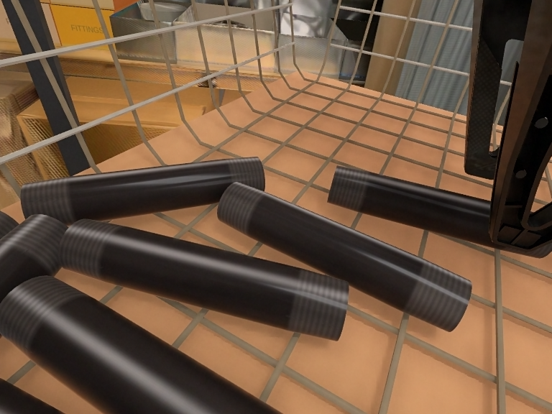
> Say whether the spot at pixel (527, 343) is located less than 2 inches from the camera that shot this. Return JSON.
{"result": false}
> what's the gap in depth from the spot at pixel (532, 391) to the spot at pixel (478, 149)
I need it in inches. Return JSON.
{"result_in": 1.5}
> Less than 3 inches between the lens and the white wire basket at (37, 56)? Return JSON.
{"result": false}
> Between the spot at pixel (174, 219) and the spot at pixel (296, 333), which is nearer the lens? Return JSON.
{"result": "spot at pixel (296, 333)"}
> From where this photo was taken, how far away is the spot at pixel (348, 408), in inches? Return JSON.
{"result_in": 3.7}
> Checking: how far is the spot at pixel (106, 166) from my camera right now, in inches? Return JSON.
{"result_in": 7.1}
